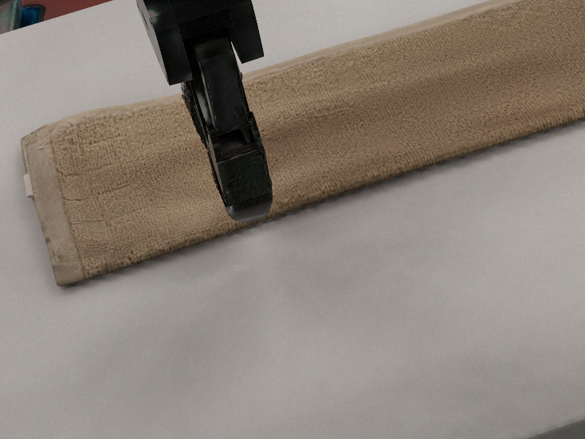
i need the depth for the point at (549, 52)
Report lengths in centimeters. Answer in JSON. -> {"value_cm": 117.0}
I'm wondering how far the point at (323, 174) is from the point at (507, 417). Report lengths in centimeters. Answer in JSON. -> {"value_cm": 24.6}
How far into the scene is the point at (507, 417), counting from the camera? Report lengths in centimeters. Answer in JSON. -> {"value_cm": 91.6}
